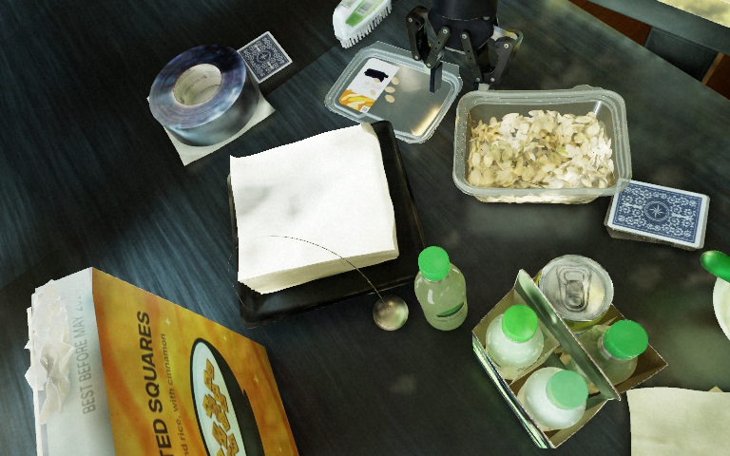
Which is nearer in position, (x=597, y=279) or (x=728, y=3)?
(x=597, y=279)

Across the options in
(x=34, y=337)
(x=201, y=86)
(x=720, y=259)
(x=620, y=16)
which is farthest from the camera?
(x=620, y=16)

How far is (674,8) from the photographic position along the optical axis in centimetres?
63.8

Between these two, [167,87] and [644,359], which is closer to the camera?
[644,359]

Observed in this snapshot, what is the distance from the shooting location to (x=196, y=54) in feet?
2.383

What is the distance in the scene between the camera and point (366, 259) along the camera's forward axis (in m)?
0.522

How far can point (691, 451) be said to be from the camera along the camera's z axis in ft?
1.429

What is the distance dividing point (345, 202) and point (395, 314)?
0.135 metres

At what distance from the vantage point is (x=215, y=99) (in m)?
0.681

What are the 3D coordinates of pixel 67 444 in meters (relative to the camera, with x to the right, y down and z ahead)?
(-0.161, 0.117, 0.261)

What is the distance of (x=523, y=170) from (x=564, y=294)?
0.201 meters

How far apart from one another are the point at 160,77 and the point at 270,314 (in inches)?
16.53

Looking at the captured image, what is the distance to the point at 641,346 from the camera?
0.335 m

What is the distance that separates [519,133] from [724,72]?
1228 mm

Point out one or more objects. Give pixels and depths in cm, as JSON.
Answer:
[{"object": "tape roll", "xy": [233, 75], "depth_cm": 69.2}, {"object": "seeds", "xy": [531, 171], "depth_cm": 53.6}]

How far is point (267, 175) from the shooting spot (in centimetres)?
56.0

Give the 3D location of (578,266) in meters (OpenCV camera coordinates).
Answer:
(0.172, 0.031, 0.388)

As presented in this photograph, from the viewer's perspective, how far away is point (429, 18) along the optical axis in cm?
56.8
